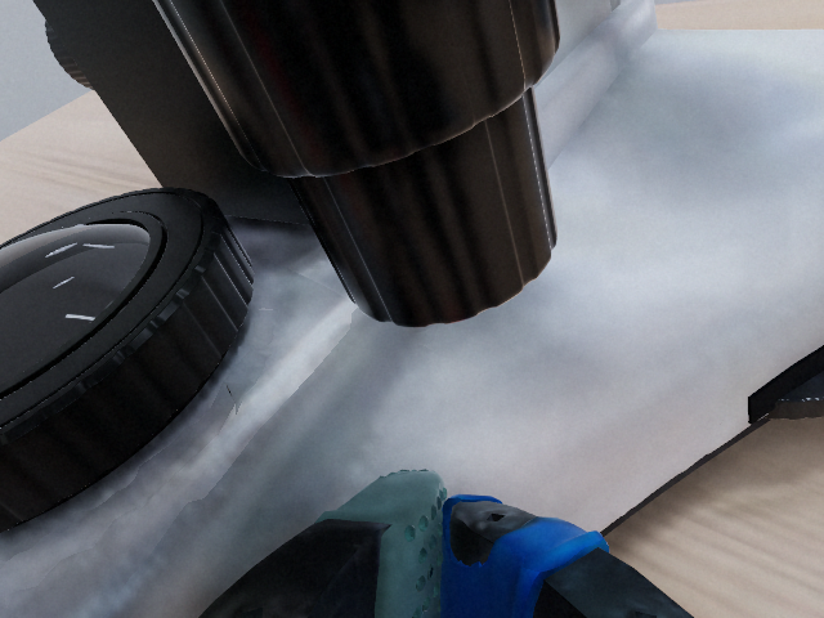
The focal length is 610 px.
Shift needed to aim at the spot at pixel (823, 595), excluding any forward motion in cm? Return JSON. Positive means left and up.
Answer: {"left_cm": -6.9, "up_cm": -2.2}
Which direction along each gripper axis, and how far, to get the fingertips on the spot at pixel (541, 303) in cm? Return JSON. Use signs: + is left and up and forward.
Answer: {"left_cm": -2.0, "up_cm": 2.7, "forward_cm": 2.4}
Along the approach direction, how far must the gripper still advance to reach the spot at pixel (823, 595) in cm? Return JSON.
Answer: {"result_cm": 0.9}
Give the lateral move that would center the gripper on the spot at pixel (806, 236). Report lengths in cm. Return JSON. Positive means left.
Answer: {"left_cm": -7.1}
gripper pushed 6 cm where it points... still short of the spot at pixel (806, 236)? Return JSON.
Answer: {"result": false}
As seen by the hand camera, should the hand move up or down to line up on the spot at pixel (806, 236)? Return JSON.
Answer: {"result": "up"}
